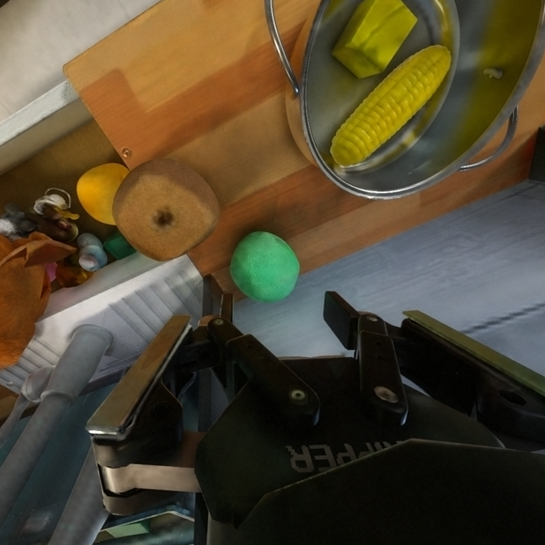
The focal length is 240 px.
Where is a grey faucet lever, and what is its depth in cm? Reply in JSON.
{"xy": [35, 380], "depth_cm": 24.2}
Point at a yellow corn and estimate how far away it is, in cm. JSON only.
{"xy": [419, 70], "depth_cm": 15.4}
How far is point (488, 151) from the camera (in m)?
0.217
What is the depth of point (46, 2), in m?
0.532
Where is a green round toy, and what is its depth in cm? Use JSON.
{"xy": [269, 265], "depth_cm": 19.6}
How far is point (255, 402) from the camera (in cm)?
7.4
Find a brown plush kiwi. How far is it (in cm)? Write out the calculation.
Position in the image: (175, 224)
Opposite edges: (127, 239), (201, 177)
Size in the image = √((201 − 127)² + (239 − 177)²) = 97 px
Real size ≈ 7.0 cm
Depth = focal length × real size / size in the image = 240 × 7.0 / 97 = 17.3 cm
